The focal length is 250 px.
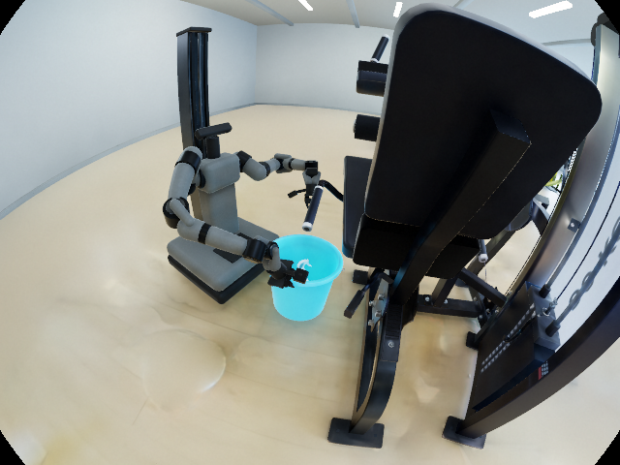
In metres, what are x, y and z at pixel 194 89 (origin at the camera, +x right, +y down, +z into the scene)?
(-0.479, -0.591, 0.858)

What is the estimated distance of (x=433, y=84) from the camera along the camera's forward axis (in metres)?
0.229

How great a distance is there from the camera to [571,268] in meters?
0.522

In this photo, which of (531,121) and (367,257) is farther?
(367,257)

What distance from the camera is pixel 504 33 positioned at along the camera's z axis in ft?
0.465

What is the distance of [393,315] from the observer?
2.203 ft

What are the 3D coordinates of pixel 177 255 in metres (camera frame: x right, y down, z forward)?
(-0.673, 0.116, 1.167)

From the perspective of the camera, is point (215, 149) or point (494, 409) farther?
point (215, 149)

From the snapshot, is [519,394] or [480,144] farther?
[519,394]

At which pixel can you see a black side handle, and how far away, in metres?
(306, 226), 0.786 metres

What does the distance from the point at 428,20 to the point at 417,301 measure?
0.609 m

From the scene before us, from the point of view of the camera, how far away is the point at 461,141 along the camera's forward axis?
286 millimetres

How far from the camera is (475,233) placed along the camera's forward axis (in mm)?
466

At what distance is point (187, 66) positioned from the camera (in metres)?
0.794

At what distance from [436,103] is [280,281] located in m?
0.704

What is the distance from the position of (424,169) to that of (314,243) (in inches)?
32.19

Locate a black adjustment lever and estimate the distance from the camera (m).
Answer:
(353,302), 0.486 m

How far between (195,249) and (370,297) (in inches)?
35.14

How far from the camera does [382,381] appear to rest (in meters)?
0.580
